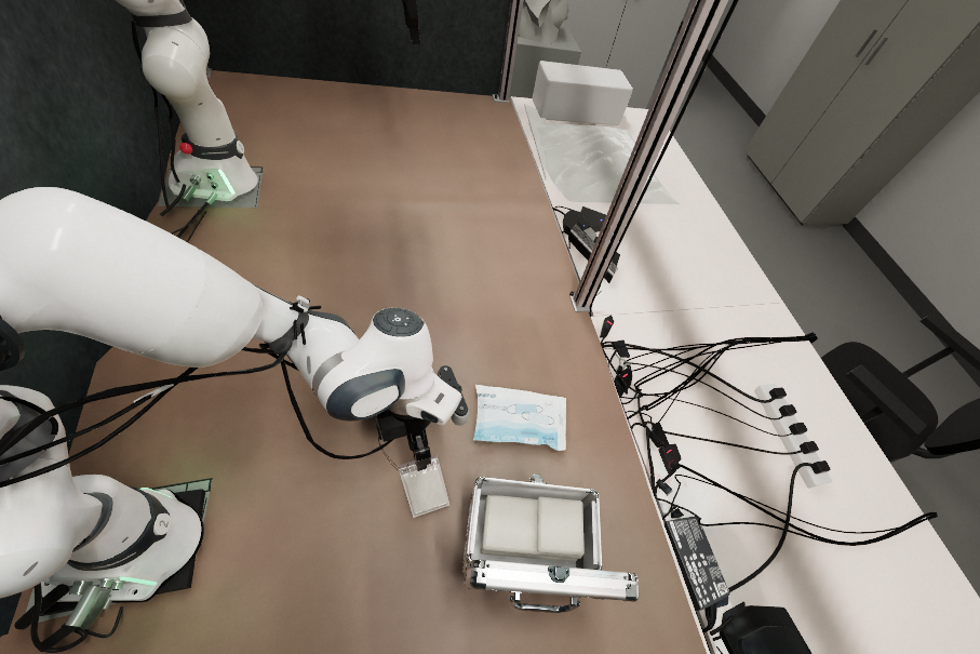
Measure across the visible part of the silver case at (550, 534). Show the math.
Physical size ≈ 23.3 cm
Endpoints: (550, 484), (550, 612)
Size in the image = 612 − 484 = 128 px
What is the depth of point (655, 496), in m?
1.034
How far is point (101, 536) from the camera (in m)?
0.584
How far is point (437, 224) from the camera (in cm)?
137.4
